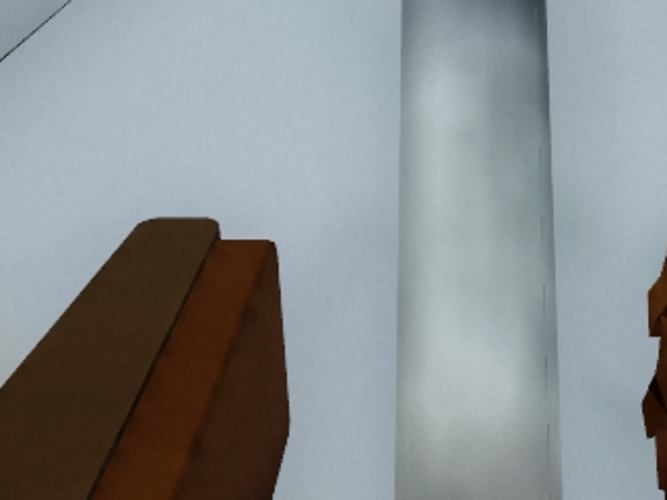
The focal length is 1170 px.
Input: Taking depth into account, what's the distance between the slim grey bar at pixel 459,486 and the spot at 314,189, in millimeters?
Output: approx. 24 millimeters
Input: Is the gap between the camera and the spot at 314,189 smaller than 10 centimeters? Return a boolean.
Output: true
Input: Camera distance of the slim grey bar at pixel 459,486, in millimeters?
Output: approx. 59 millimeters
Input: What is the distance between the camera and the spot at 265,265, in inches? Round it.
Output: approx. 2 inches
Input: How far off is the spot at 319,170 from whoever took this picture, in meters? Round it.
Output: approx. 0.08 meters
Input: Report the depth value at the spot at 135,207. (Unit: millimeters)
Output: approx. 77 millimeters
